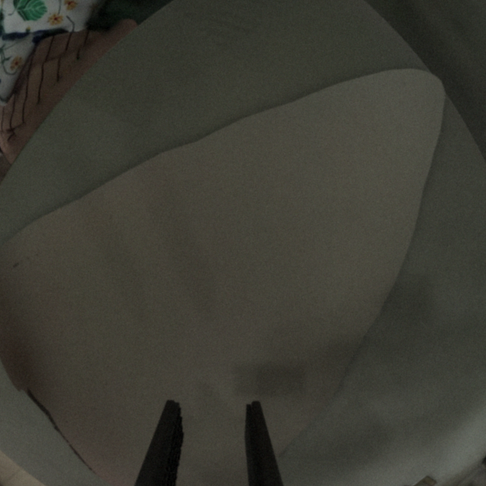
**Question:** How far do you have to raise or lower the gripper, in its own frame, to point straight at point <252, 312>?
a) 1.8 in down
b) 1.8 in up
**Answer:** b

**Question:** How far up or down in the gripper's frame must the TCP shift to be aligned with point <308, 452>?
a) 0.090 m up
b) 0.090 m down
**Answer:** b

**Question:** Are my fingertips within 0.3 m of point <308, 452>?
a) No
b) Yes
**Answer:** b

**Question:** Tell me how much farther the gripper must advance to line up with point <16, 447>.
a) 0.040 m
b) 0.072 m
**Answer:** a

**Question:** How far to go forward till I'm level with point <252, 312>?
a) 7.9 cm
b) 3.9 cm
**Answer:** b

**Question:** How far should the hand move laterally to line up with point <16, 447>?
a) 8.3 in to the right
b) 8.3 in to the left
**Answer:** b

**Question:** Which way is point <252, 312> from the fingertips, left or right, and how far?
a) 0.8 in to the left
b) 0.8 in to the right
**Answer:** b

